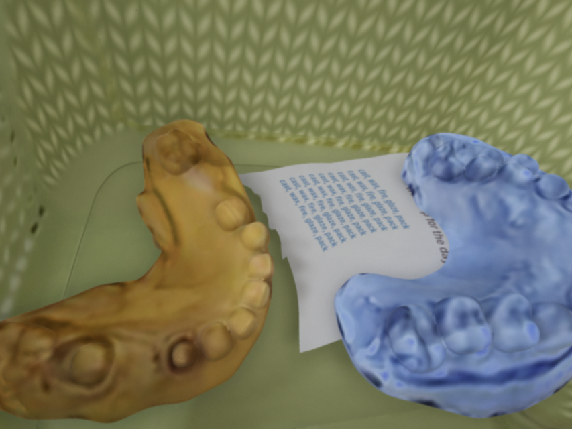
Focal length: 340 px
which is nearer, the point at (139, 199) or the blue dental cast near (479, 337)
Return JSON.
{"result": "blue dental cast near (479, 337)"}
which is nearer, the white printed paper near (371, 195) or the yellow dental cast near (94, 352)
Return JSON.
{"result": "yellow dental cast"}
which is nearer, the point at (29, 251) or the point at (123, 391)
Return JSON.
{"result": "point at (123, 391)"}
